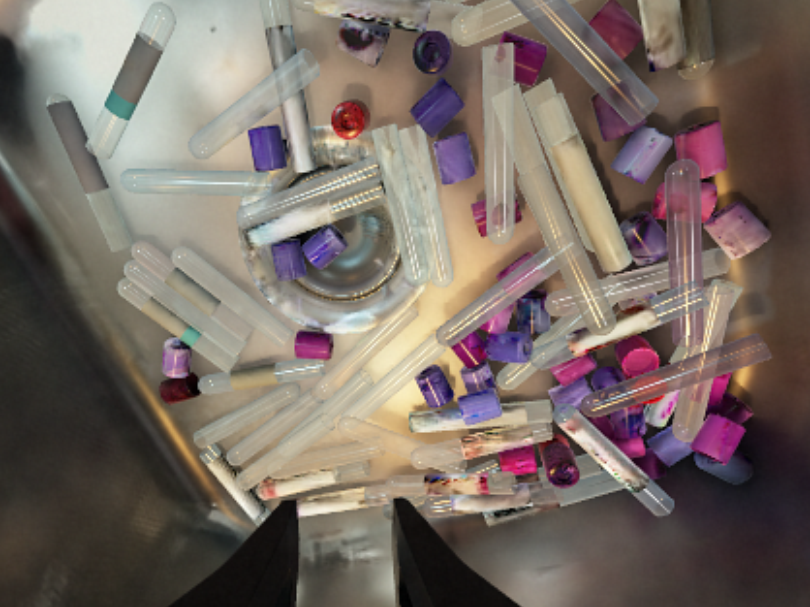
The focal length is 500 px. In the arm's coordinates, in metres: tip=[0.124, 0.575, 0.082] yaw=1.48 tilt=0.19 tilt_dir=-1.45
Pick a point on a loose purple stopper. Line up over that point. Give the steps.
Loose purple stopper: at (502, 346)
Where the gripper would land: (407, 290)
Offset right in the picture ≈ 0.050 m
Offset up in the picture ≈ -0.020 m
Picture right, in the arm's axes = (cos(yaw), sin(yaw)) = (cos(1.48), sin(1.48)) = (0.091, 0.996)
Picture up, in the arm's axes = (-sin(yaw), cos(yaw)) = (-0.996, 0.091)
Move = offset right × picture right + offset up × picture up = 0.050 × (0.091, 0.996) + (-0.020) × (-0.996, 0.091) = (0.024, 0.048) m
Target = tip + move = (0.124, 0.575) + (0.024, 0.048) = (0.148, 0.623) m
Distance to move = √(0.024² + 0.048²) = 0.054 m
Lined up already (within 0.02 m)? 0.054 ≥ 0.02, so no
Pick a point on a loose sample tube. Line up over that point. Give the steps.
Loose sample tube: at (632, 287)
Where the gripper would land: (407, 290)
Offset right in the picture ≈ 0.100 m
Offset up in the picture ≈ 0.015 m
Picture right, in the arm's axes = (cos(yaw), sin(yaw)) = (cos(1.48), sin(1.48)) = (0.091, 0.996)
Picture up, in the arm's axes = (-sin(yaw), cos(yaw)) = (-0.996, 0.091)
Move = offset right × picture right + offset up × picture up = 0.100 × (0.091, 0.996) + 0.015 × (-0.996, 0.091) = (-0.006, 0.101) m
Target = tip + move = (0.124, 0.575) + (-0.006, 0.101) = (0.118, 0.676) m
Distance to move = √((-0.006)² + 0.101²) = 0.101 m
Lined up already (within 0.02 m)? 0.101 ≥ 0.02, so no
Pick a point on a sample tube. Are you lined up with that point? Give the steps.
Sample tube: at (681, 377)
Where the gripper would land: (407, 290)
Offset right in the picture ≈ 0.125 m
Offset up in the picture ≈ -0.021 m
Picture right, in the arm's axes = (cos(yaw), sin(yaw)) = (cos(1.48), sin(1.48)) = (0.091, 0.996)
Picture up, in the arm's axes = (-sin(yaw), cos(yaw)) = (-0.996, 0.091)
Move = offset right × picture right + offset up × picture up = 0.125 × (0.091, 0.996) + (-0.021) × (-0.996, 0.091) = (0.032, 0.123) m
Target = tip + move = (0.124, 0.575) + (0.032, 0.123) = (0.156, 0.698) m
Distance to move = √(0.032² + 0.123²) = 0.127 m
Lined up (within 0.02 m)? 0.127 ≥ 0.02, so no
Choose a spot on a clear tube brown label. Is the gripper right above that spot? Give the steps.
Clear tube brown label: at (109, 225)
Where the gripper would land: (407, 290)
Offset right in the picture ≈ -0.157 m
Offset up in the picture ≈ 0.033 m
Picture right, in the arm's axes = (cos(yaw), sin(yaw)) = (cos(1.48), sin(1.48)) = (0.091, 0.996)
Picture up, in the arm's axes = (-sin(yaw), cos(yaw)) = (-0.996, 0.091)
Move = offset right × picture right + offset up × picture up = -0.157 × (0.091, 0.996) + 0.033 × (-0.996, 0.091) = (-0.047, -0.153) m
Target = tip + move = (0.124, 0.575) + (-0.047, -0.153) = (0.077, 0.422) m
Distance to move = √((-0.047)² + (-0.153)²) = 0.160 m
Lined up (within 0.02 m)? 0.160 ≥ 0.02, so no
